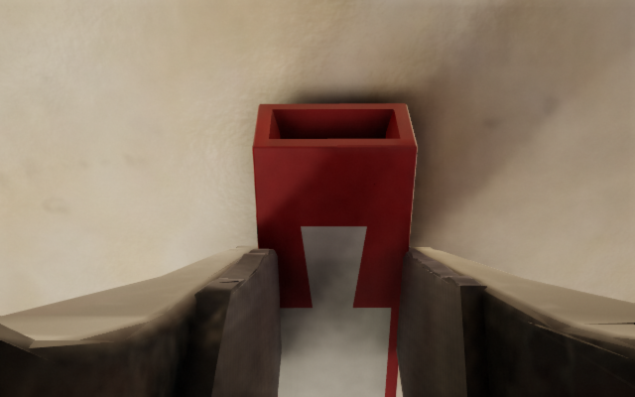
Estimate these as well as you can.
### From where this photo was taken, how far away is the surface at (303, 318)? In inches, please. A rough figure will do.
4 in.

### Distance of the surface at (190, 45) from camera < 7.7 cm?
No.

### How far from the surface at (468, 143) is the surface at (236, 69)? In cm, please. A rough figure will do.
4 cm.

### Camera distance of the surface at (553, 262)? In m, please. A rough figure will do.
0.12 m.

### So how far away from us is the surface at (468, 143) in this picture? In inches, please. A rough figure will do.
4 in.

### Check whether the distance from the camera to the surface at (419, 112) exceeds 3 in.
Yes.

